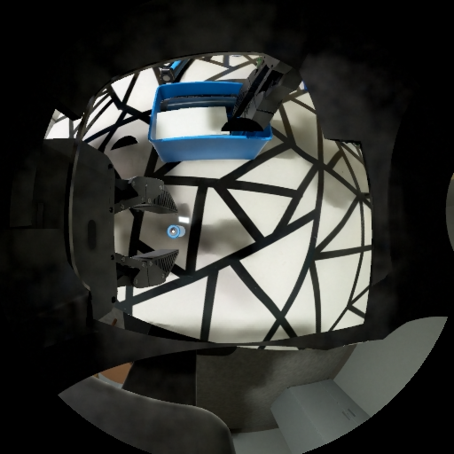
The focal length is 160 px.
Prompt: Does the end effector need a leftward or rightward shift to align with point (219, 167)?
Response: right

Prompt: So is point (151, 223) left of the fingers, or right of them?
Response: left

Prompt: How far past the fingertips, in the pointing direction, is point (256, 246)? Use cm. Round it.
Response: roughly 11 cm

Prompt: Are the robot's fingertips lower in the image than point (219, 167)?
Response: yes

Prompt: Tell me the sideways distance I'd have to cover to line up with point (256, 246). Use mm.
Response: right 122 mm

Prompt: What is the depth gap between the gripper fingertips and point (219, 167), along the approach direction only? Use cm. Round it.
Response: roughly 9 cm

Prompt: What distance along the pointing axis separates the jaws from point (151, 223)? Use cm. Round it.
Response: roughly 6 cm

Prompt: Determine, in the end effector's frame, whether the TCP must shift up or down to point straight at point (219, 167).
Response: up

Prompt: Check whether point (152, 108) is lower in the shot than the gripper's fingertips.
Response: no

